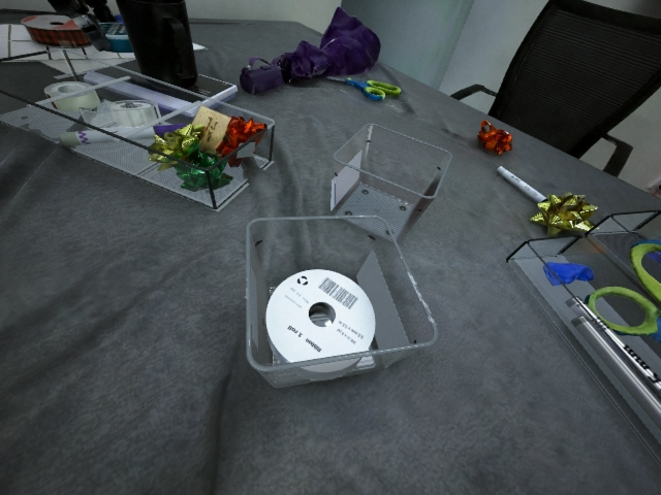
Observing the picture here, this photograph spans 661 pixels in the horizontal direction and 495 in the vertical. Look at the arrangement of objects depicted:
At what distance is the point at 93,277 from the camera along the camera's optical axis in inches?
8.40

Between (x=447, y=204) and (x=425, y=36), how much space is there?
1987mm

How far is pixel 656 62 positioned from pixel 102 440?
147.9 centimetres

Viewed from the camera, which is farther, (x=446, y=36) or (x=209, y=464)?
(x=446, y=36)

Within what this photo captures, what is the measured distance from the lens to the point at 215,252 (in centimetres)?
24.6

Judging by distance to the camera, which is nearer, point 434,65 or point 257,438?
point 257,438

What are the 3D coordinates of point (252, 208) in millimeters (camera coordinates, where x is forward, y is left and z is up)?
(297, 86, 43)

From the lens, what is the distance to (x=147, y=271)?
22.9 cm

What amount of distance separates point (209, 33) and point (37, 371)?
0.841 m

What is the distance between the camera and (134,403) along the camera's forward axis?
16.9 centimetres

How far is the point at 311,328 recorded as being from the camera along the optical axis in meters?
0.192

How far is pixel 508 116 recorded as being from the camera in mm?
1134

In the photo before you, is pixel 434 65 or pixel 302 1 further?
pixel 434 65

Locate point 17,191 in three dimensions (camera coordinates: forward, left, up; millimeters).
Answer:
(266, 308, 55)

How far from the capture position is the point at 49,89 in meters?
0.358

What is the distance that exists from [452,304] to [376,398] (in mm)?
120

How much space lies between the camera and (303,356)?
17.9 centimetres
